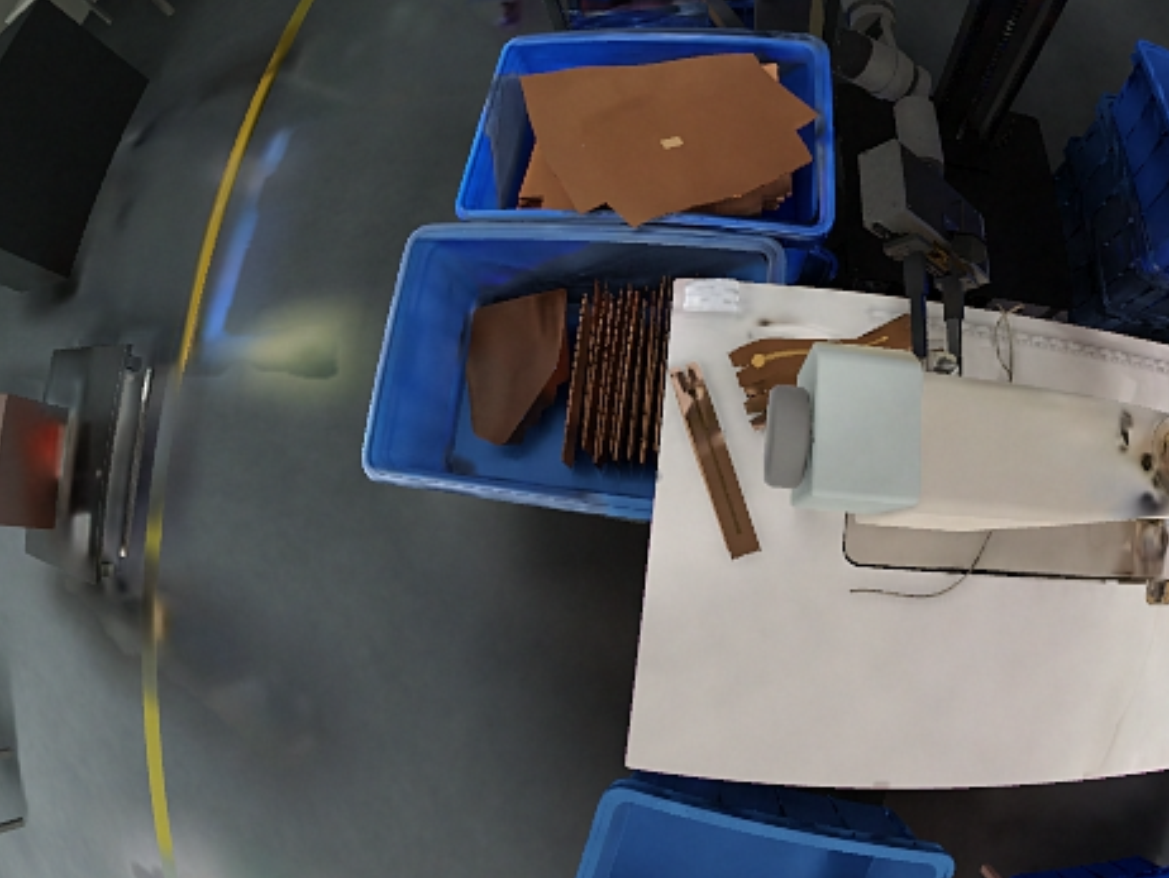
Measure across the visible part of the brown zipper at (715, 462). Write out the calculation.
True span: about 18.8 cm
Edge pixels: (688, 379), (746, 553)
Span in pixels = sqrt((746 - 688)^2 + (553 - 379)^2) = 183 px
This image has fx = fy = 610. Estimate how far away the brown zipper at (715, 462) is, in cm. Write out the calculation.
Depth = focal length * true span / span in pixels = 610 * 18.8 / 183 = 62.7 cm
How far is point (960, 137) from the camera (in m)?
0.990
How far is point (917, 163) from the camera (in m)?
0.447
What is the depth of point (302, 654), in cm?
151.2
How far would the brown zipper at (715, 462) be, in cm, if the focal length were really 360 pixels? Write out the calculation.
Depth = focal length * true span / span in pixels = 360 * 18.8 / 183 = 37.0 cm
